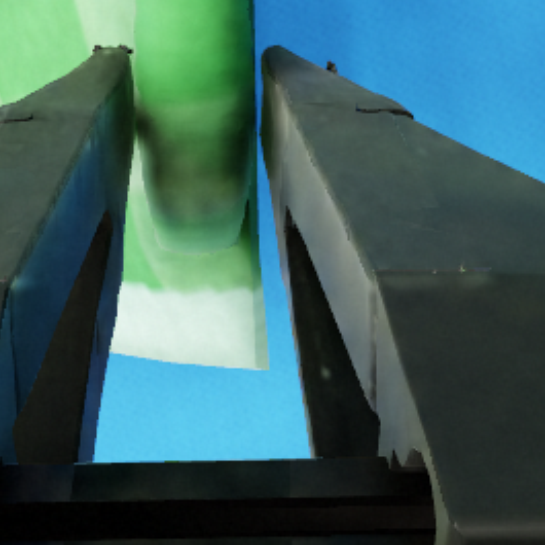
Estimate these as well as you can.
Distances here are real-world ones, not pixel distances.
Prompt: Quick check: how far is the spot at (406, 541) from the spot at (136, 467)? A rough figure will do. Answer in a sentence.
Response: In the real scene, the spot at (406, 541) and the spot at (136, 467) are separated by 2 centimetres, point to point.

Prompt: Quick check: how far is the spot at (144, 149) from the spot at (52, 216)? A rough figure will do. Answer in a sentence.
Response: In the real scene, the spot at (144, 149) and the spot at (52, 216) are separated by 4 centimetres, point to point.

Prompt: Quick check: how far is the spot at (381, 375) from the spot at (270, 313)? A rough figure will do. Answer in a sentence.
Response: In the real scene, the spot at (381, 375) and the spot at (270, 313) are separated by 14 centimetres, point to point.

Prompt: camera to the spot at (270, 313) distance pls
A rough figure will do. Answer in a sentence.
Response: From the viewpoint of this photo, the spot at (270, 313) is 23 centimetres away.

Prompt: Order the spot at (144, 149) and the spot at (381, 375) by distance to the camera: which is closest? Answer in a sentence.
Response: Of the spot at (144, 149) and the spot at (381, 375), nearest the camera position is the spot at (381, 375).

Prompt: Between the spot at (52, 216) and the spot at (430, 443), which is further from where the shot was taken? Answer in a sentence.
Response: Of the spot at (430, 443) and the spot at (52, 216), the more distant from the viewpoint is the spot at (52, 216).

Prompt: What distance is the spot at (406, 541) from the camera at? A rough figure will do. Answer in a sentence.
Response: The camera's distance to the spot at (406, 541) comes out to 9 centimetres.

